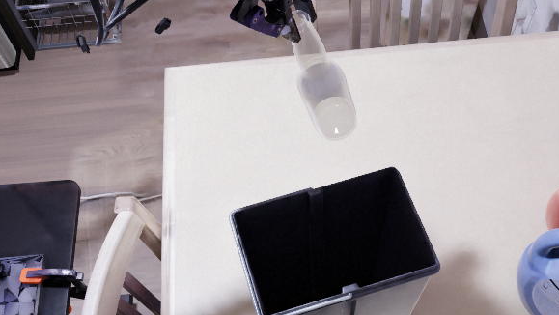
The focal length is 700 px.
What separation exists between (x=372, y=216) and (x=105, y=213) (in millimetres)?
1350

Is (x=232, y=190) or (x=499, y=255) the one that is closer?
(x=499, y=255)

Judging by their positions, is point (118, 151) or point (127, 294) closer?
point (127, 294)

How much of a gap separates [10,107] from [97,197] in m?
0.497

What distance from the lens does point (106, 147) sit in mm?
2274

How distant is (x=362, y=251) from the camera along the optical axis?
42.00 inches

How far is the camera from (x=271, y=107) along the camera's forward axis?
1.371m

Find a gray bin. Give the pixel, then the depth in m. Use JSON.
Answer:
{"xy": [359, 239], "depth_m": 1.026}

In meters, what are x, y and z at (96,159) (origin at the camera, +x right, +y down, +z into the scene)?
(-0.589, 0.008, 2.252)

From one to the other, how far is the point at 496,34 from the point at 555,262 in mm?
703

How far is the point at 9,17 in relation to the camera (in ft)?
7.518

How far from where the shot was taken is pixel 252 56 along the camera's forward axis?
243.3cm

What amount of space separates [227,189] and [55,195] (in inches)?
13.20

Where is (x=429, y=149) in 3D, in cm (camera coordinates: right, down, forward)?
(27.6, -1.5, 130.4)

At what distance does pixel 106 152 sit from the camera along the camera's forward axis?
7.431ft

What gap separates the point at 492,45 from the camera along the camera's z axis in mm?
1419

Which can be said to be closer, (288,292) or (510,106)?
(288,292)

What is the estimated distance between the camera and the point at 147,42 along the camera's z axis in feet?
8.171
